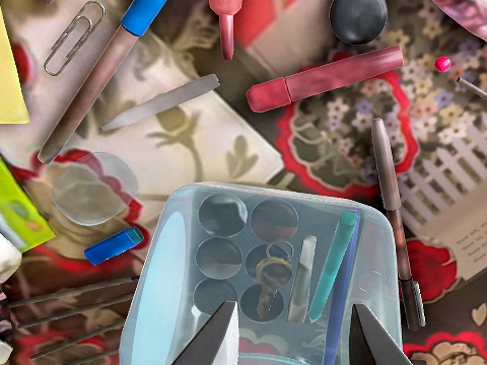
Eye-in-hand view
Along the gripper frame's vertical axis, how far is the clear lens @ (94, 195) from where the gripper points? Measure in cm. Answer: down by 4.7
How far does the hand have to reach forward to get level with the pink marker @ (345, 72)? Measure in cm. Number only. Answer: 13.6
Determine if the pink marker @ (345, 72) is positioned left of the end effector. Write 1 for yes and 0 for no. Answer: 0
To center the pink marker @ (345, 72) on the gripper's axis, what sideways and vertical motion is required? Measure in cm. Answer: right by 2.2 and up by 2.1
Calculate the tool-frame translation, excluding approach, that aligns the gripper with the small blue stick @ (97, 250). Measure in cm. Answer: left by 11.4 and down by 8.1
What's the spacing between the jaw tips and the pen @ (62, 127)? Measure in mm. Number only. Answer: 178
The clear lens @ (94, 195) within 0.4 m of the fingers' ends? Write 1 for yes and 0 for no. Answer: 1
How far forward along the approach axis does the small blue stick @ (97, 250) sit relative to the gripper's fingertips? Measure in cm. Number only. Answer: 13.1
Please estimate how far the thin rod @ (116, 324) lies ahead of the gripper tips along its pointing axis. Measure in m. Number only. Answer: 0.130
